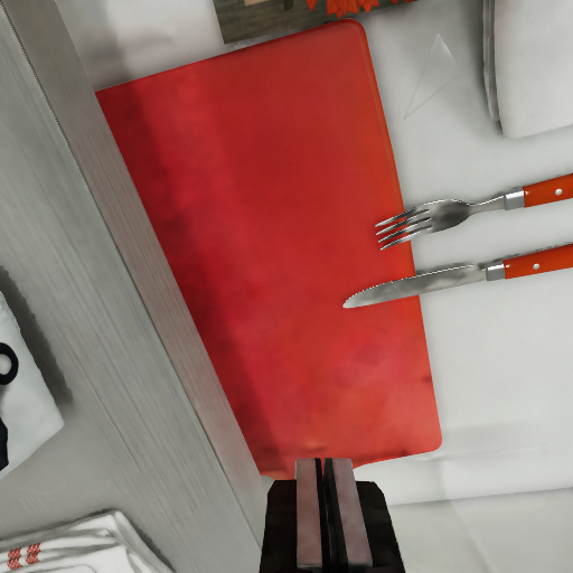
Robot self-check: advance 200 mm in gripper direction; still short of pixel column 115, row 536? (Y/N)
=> N.
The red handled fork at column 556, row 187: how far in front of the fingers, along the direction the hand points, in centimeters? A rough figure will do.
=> Roughly 24 cm ahead of the tips.
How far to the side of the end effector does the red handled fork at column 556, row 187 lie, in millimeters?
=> 176 mm right.
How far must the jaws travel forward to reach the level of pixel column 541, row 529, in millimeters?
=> Approximately 280 mm.
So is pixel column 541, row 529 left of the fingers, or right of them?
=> I'm going with right.
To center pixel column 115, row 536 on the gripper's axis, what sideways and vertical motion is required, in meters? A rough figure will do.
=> It's 0.11 m left and 0.13 m down.
